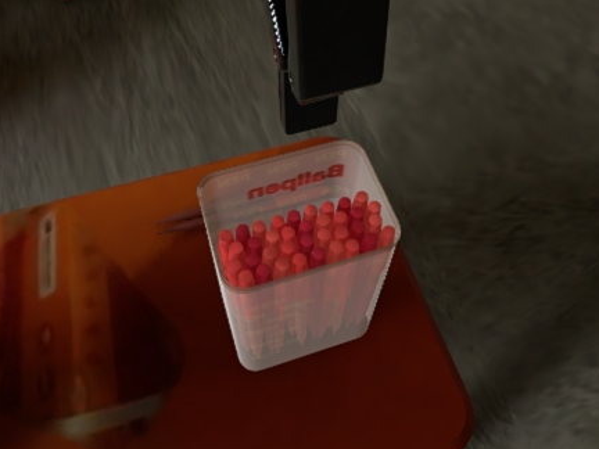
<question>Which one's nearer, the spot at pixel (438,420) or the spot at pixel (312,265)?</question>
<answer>the spot at pixel (312,265)</answer>
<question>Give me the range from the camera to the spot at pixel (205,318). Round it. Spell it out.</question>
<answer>forty-three centimetres</answer>
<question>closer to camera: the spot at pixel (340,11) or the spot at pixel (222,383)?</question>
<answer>the spot at pixel (340,11)</answer>
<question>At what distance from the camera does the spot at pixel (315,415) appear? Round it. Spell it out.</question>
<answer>forty centimetres</answer>
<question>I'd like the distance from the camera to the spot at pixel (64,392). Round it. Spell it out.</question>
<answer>forty-one centimetres</answer>
